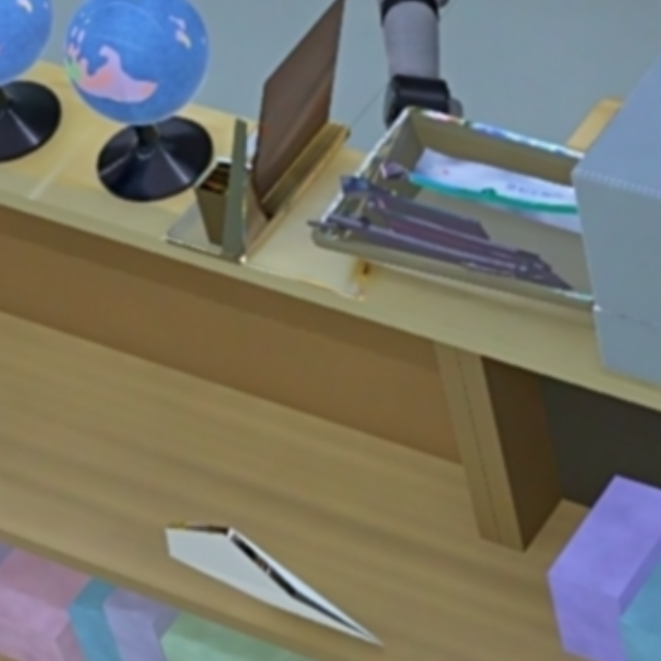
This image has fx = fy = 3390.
Prompt: What's the distance to the surface at x=382, y=155 from the camera position (m)?
Response: Roughly 3.38 meters

Prompt: Estimate the distance that separates the brown rectangular board near x=302, y=105 and the surface at x=656, y=291. Report lengths in m.
Response: Roughly 0.51 meters

Prompt: how far away is the brown rectangular board near x=302, y=105 from the camera in this shot
Report lengths in m.
Response: Roughly 3.43 meters

Prompt: If I'm looking through this camera, how far away is the surface at x=278, y=208 (m)?
Response: Roughly 3.46 meters

Prompt: is the surface at x=656, y=291 further away than 1.3 meters from cam
(yes/no)
Response: Yes

